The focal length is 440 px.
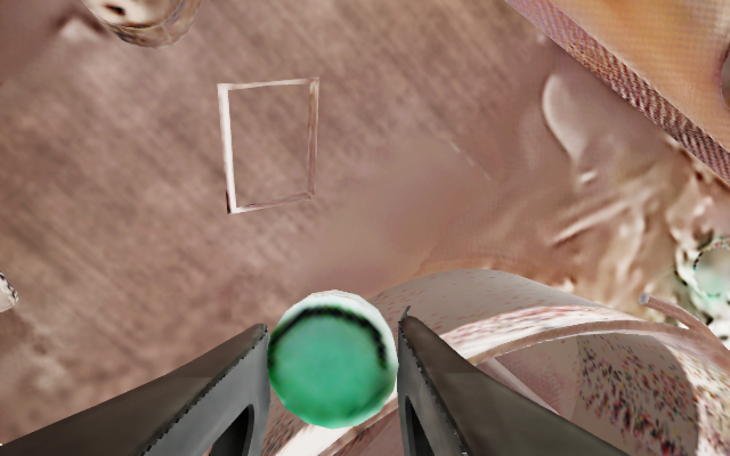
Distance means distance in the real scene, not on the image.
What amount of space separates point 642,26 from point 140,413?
0.651ft

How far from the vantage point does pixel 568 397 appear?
0.688ft

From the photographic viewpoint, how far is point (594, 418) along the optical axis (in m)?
0.200

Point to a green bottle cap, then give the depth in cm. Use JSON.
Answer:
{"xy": [347, 371], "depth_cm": 9.4}

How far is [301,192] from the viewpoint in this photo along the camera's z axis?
0.560 ft

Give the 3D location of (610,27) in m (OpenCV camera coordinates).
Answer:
(0.091, -0.074, 0.164)

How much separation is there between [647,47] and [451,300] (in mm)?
122

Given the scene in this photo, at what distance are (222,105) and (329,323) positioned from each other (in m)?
0.099

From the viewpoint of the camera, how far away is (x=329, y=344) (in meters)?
0.095

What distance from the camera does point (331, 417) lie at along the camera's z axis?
9.4cm

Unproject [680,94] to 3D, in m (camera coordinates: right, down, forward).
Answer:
(0.124, -0.053, 0.174)

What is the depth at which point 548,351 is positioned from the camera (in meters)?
0.203

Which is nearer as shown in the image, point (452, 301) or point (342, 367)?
point (342, 367)

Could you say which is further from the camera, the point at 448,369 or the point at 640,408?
the point at 640,408

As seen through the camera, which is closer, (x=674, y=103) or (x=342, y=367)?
(x=342, y=367)

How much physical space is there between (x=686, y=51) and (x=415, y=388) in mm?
179

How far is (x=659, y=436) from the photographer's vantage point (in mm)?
169

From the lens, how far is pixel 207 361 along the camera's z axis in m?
0.072
